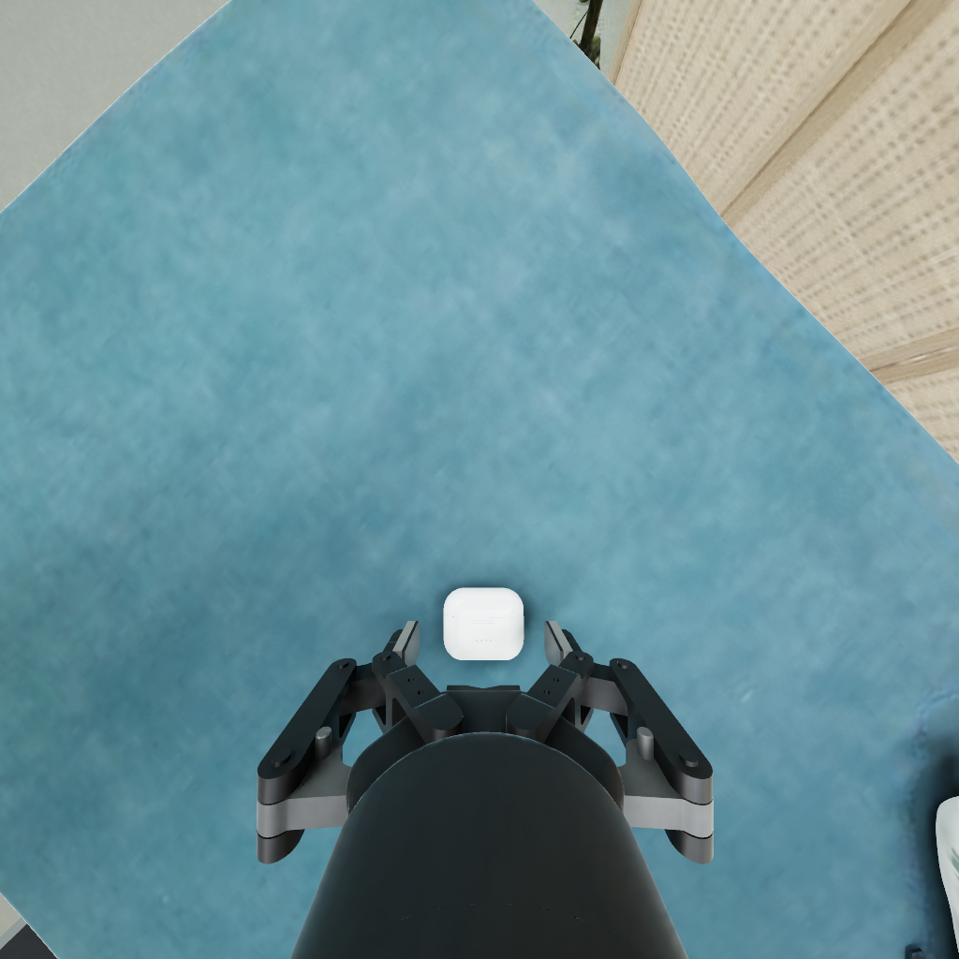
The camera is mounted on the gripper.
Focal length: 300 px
how far left right up down to get on the point at (x=25, y=399)
In centimeters, please.
Answer:
Left 32.8 cm, up 15.7 cm
What's the fingertip-to-target distance if the target is the point at (x=348, y=547) (centimeters)?
Answer:
10.9 cm
Must the end effector translate rightward to align with the point at (x=826, y=509)? (yes/no)
Answer:
Yes
